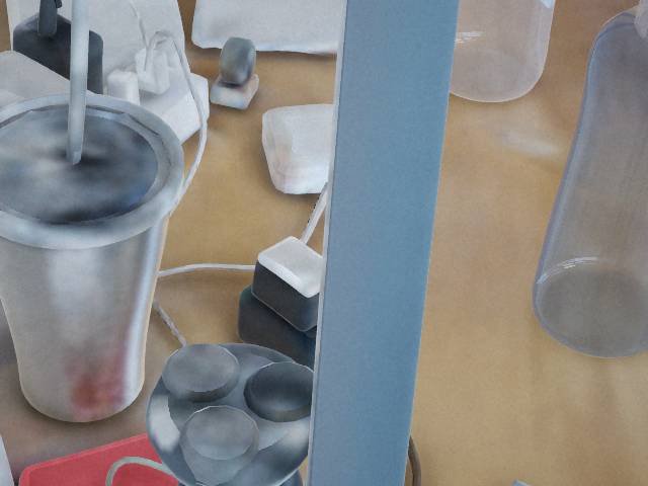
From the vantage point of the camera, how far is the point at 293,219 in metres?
0.728

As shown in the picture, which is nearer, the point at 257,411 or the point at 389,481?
the point at 389,481

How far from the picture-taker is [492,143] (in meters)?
0.785

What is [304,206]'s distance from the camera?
0.736 meters

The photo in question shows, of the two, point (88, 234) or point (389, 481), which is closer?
point (389, 481)

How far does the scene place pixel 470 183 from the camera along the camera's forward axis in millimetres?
758

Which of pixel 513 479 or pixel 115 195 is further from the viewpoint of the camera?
pixel 513 479

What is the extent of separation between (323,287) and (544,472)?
13.67 inches

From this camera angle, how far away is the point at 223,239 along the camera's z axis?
0.713m

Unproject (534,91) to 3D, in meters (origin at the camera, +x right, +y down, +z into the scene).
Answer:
(0.115, -0.083, 0.822)

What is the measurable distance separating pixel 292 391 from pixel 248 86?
369mm

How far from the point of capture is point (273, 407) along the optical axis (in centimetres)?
43.6

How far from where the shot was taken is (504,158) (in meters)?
0.776

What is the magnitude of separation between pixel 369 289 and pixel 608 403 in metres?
0.378

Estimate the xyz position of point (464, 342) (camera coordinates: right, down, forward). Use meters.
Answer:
(0.063, 0.045, 0.672)

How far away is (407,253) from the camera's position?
0.291 metres
